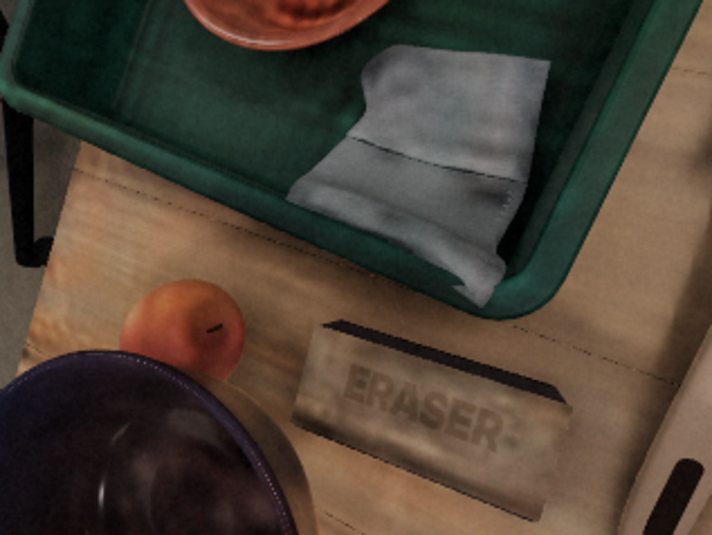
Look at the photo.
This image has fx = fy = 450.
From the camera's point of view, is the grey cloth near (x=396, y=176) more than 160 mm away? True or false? True
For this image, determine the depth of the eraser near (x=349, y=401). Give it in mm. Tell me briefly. The camera is 236 mm from the eraser near (x=349, y=401).
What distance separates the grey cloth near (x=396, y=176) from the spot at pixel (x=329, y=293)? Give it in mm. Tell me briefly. Close to 85 mm.
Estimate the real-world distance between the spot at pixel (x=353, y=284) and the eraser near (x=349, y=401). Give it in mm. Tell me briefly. About 74 mm apart.
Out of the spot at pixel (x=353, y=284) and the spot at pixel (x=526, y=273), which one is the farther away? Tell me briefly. The spot at pixel (x=353, y=284) is further.
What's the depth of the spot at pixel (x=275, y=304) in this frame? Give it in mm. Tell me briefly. That's 293 mm.
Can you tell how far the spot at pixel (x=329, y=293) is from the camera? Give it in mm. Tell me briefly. Depth: 284 mm.
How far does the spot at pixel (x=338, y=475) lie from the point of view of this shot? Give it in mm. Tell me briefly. 279 mm, roughly.
